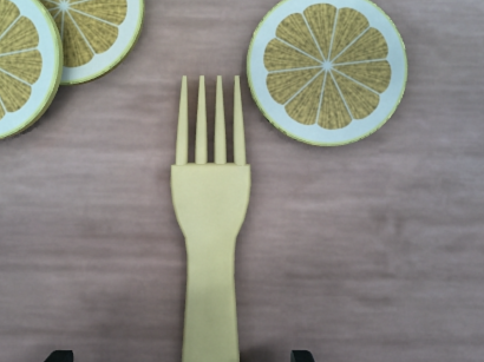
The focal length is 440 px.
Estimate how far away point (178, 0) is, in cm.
16.4
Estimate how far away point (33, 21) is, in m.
0.15
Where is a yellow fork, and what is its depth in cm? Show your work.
Pixel: (209, 281)
Endpoints: (177, 219), (244, 219)
Apparent span = 244 - 177 = 67 px
Actual span ≈ 2.3 cm
Depth = focal length * actual span / apparent span = 440 * 2.3 / 67 = 15.1 cm
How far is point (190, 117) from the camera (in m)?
0.16
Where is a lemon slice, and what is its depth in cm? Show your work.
Pixel: (321, 72)
Endpoints: (246, 67), (406, 67)
Apparent span = 406 - 246 = 160 px
Actual span ≈ 5.7 cm
Depth = focal length * actual span / apparent span = 440 * 5.7 / 160 = 15.7 cm
